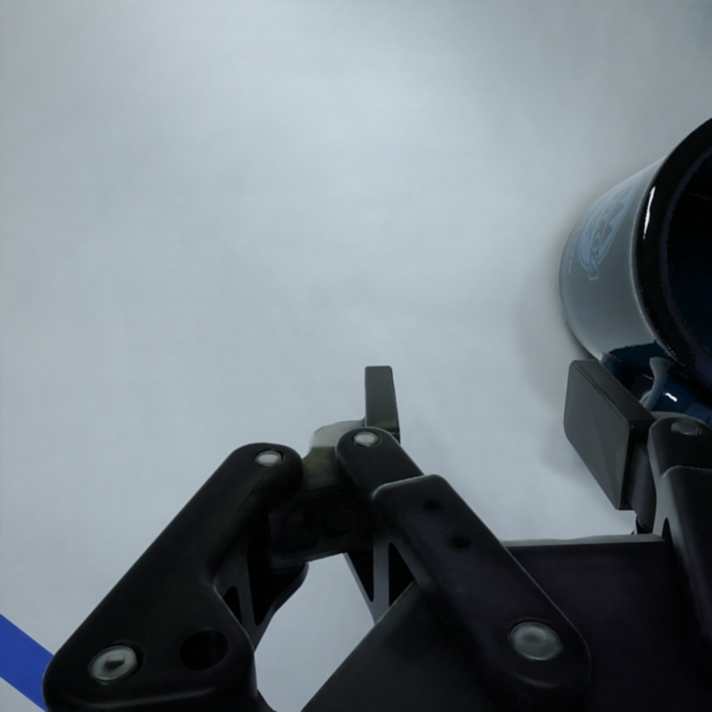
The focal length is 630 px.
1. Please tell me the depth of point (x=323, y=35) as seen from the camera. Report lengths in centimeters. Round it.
I'd say 29 centimeters.
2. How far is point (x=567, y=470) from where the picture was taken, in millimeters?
Somewhere near 297 millimeters.
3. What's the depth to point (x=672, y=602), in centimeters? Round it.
Roughly 8 centimeters from the viewpoint.
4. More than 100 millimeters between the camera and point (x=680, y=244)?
yes
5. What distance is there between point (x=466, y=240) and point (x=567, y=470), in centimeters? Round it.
Roughly 12 centimeters in a straight line.
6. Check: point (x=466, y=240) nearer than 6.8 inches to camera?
no
